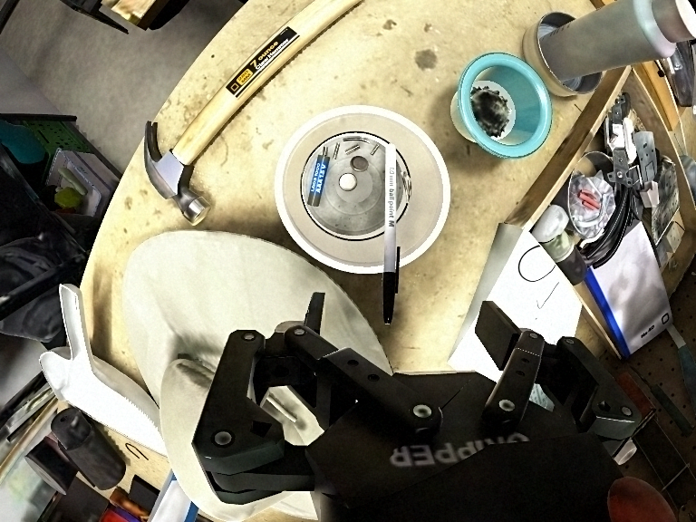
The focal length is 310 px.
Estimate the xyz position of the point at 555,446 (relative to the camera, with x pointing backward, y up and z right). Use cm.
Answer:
(-3.9, -3.2, 3.6)

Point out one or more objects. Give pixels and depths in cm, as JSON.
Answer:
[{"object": "white dustpan", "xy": [120, 399], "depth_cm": 34.8}, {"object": "blue container", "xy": [535, 112], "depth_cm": 19.4}, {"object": "ballpoint pen", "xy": [391, 264], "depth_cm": 21.2}, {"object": "hammer", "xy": [264, 61], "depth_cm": 21.0}, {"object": "white rectangular packet", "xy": [633, 315], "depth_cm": 25.9}]

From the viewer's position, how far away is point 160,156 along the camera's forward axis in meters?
0.25

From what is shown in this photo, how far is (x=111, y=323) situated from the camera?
0.31 metres

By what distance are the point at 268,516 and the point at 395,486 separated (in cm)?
62.0

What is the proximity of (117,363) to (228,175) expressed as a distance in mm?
312

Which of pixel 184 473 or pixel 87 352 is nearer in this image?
pixel 184 473

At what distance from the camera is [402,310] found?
30.3 cm

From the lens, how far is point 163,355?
29.4cm

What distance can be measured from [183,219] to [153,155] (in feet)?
0.23

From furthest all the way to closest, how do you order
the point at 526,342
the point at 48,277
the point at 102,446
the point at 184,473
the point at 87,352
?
the point at 48,277 → the point at 102,446 → the point at 87,352 → the point at 184,473 → the point at 526,342

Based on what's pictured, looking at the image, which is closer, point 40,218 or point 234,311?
point 234,311

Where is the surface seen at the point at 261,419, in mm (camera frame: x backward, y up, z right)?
(-71, -41, -22)

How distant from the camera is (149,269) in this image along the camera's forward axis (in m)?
0.25

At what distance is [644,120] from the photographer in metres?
0.22

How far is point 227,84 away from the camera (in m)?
0.22

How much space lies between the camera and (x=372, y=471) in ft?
0.20

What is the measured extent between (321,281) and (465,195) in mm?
157
